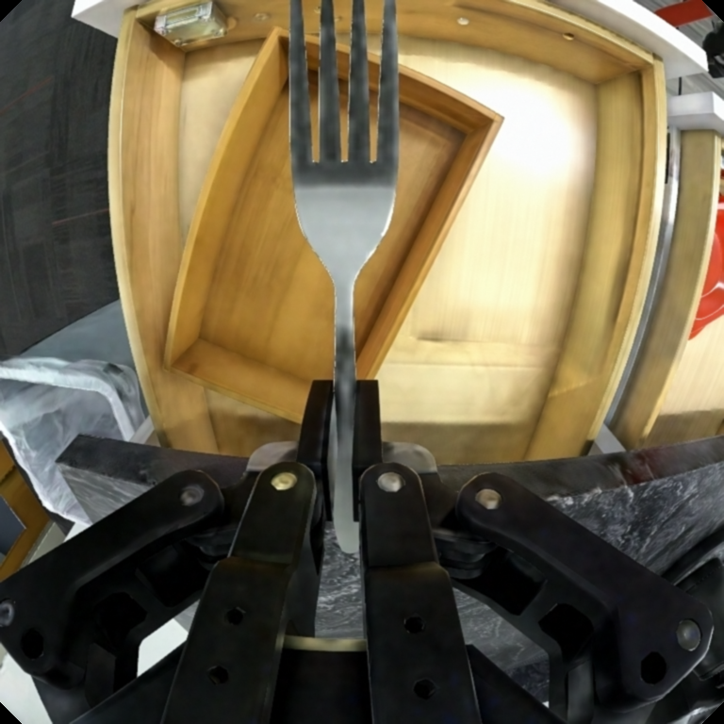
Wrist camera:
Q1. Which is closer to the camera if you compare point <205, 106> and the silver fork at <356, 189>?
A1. silver fork at <356, 189>

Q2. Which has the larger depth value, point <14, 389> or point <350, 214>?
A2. point <14, 389>

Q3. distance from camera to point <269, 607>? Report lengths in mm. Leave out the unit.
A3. 35

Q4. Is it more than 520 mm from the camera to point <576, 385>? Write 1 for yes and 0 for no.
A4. 0

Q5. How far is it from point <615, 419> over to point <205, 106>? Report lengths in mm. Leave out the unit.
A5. 484

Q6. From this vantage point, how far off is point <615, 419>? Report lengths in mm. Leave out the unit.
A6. 291

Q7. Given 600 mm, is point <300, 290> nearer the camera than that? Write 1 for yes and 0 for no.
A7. 1

